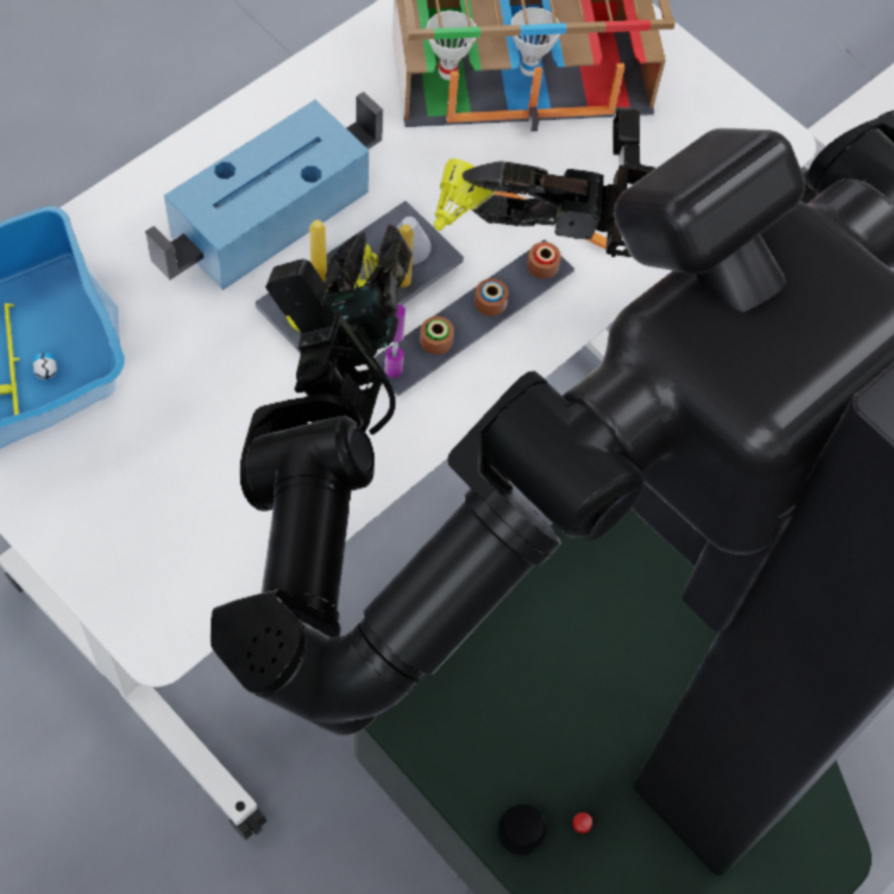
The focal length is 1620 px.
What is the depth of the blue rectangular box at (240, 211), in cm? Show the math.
Actual span ≈ 35.7 cm
Edges: (156, 265), (382, 122)
Span in the image = √((382 - 156)² + (265 - 122)²) = 267 px
Depth = focal length · actual span / span in the image = 1620 · 35.7 / 267 = 216.6 cm
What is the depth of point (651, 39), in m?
2.196
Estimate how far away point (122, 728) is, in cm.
259.2
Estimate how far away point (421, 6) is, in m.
2.180
